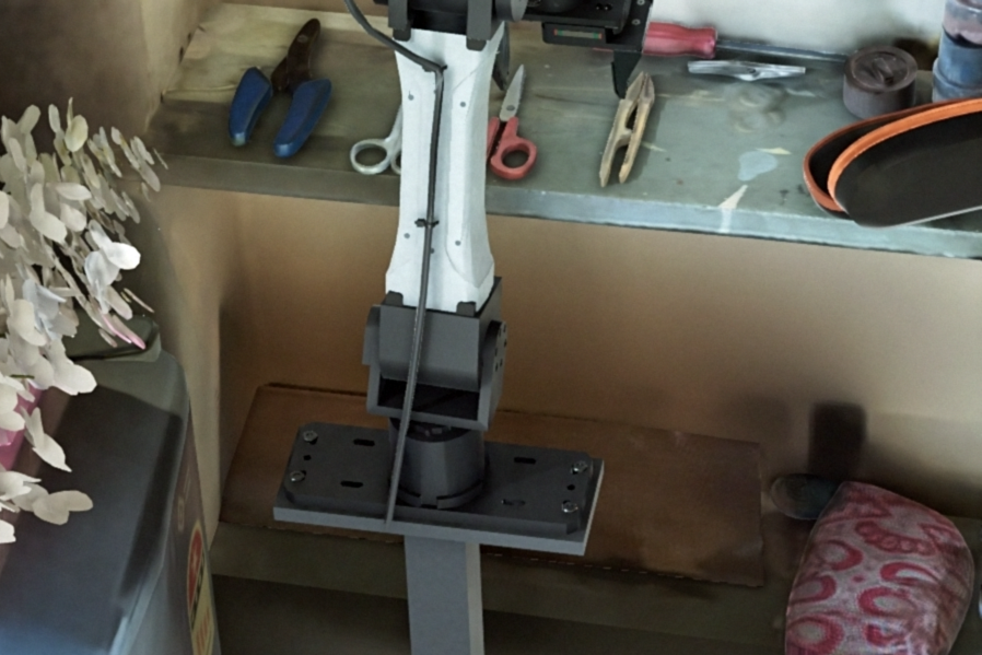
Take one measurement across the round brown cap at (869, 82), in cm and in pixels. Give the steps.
True size ≈ 5.3 cm
Edges: (844, 82), (916, 82)
Size in the image = 916 - 844 = 72 px
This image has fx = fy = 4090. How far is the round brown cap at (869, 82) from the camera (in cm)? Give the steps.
Depth = focal length * true size / size in the image = 4090 * 5.3 / 72 = 301.1 cm
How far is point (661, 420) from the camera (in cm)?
334.7
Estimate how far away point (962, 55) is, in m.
2.966
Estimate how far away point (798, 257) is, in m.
3.197
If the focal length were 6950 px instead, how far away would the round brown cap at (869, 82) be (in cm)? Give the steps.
Depth = focal length * true size / size in the image = 6950 * 5.3 / 72 = 511.6 cm
